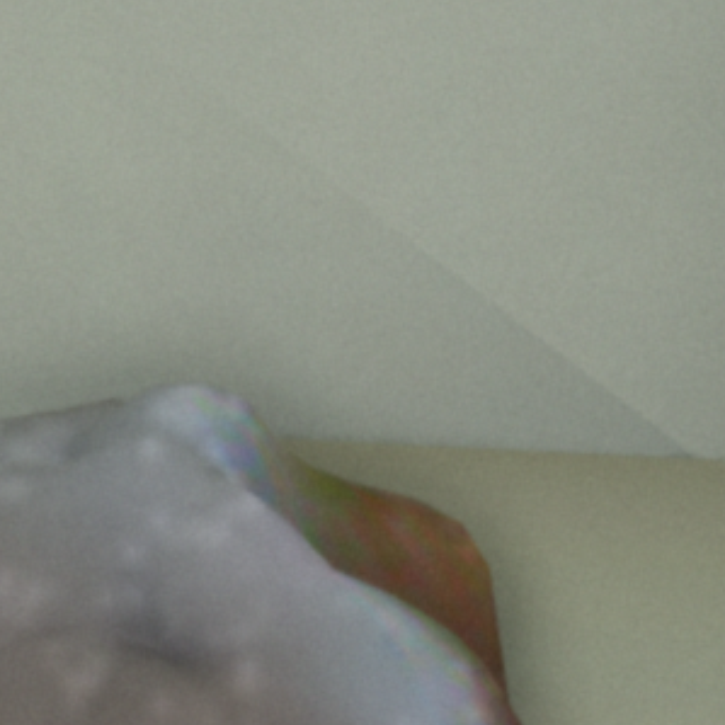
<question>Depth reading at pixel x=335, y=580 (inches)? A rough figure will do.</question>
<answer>Around 10 inches.</answer>
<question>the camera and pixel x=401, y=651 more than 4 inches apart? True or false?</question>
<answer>True.</answer>
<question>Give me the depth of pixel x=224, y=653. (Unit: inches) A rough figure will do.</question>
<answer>Close to 10 inches.</answer>
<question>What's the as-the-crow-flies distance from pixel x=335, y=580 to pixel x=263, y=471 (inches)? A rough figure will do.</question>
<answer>Roughly 1 inch in a straight line.</answer>
